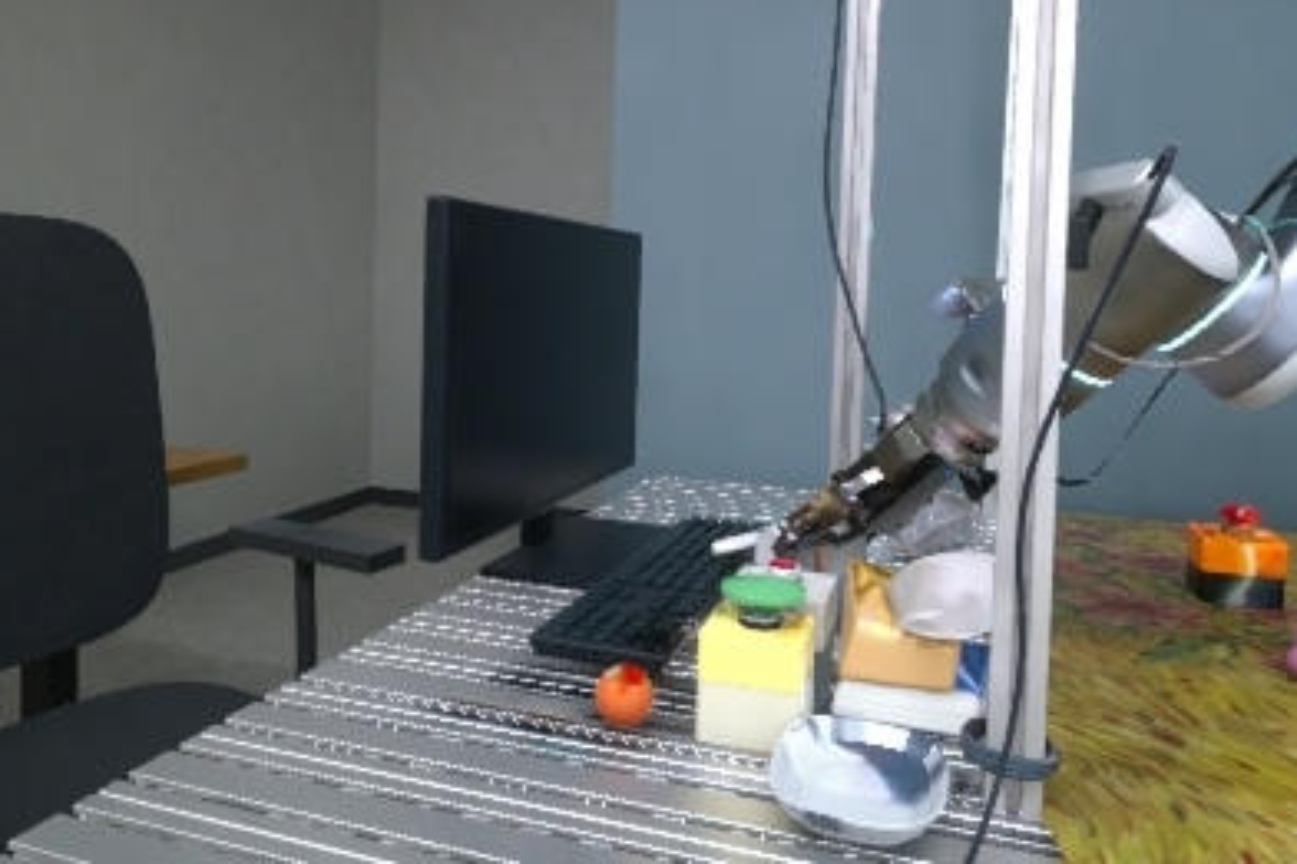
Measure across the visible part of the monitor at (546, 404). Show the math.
Real span ≈ 37.9 cm
Edge pixels: (543, 582), (551, 215)
Span in the image = √((551 − 543)² + (582 − 215)²) = 367 px
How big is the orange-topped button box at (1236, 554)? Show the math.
Real span ≈ 10.0 cm
Edge pixels: (1233, 605), (1241, 503)
Span in the image = √((1241 − 1233)² + (605 − 503)²) = 102 px
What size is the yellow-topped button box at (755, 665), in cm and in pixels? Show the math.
Real span ≈ 11.3 cm
Edge pixels: (752, 750), (760, 572)
Span in the image = √((760 − 752)² + (750 − 572)²) = 178 px
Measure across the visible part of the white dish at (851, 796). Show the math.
Real span ≈ 9.8 cm
Edge pixels: (771, 763), (945, 798)
Span in the image = √((945 − 771)² + (798 − 763)²) = 177 px
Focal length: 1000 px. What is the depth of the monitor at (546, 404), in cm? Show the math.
Depth = focal length × real span ÷ span in the image = 1000 × 37.9 ÷ 367 = 103.3 cm
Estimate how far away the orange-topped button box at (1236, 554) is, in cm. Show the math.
Depth = focal length × real span ÷ span in the image = 1000 × 10.0 ÷ 102 = 98.0 cm
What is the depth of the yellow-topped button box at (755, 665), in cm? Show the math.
Depth = focal length × real span ÷ span in the image = 1000 × 11.3 ÷ 178 = 63.5 cm
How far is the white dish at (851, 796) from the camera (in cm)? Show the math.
Depth = focal length × real span ÷ span in the image = 1000 × 9.8 ÷ 177 = 55.4 cm
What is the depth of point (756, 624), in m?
0.668
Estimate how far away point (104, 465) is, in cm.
134.5
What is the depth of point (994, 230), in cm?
145.0
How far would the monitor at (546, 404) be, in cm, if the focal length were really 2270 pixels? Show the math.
Depth = focal length × real span ÷ span in the image = 2270 × 37.9 ÷ 367 = 234.4 cm
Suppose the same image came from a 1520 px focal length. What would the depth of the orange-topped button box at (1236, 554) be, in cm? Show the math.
Depth = focal length × real span ÷ span in the image = 1520 × 10.0 ÷ 102 = 149.0 cm
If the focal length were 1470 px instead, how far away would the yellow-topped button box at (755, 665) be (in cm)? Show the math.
Depth = focal length × real span ÷ span in the image = 1470 × 11.3 ÷ 178 = 93.3 cm
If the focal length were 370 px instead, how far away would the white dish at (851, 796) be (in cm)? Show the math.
Depth = focal length × real span ÷ span in the image = 370 × 9.8 ÷ 177 = 20.5 cm
